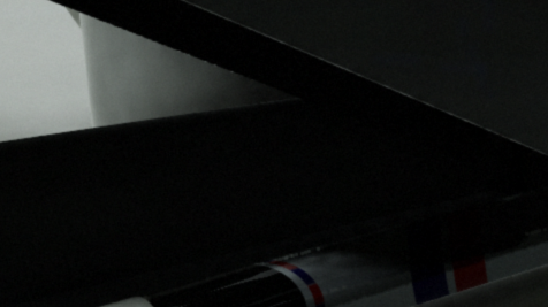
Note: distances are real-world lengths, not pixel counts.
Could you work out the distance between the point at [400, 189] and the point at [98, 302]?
83 millimetres
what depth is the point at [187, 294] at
146 millimetres
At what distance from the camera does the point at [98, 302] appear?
184 millimetres
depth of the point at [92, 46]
244 millimetres
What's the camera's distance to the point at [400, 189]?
234 millimetres
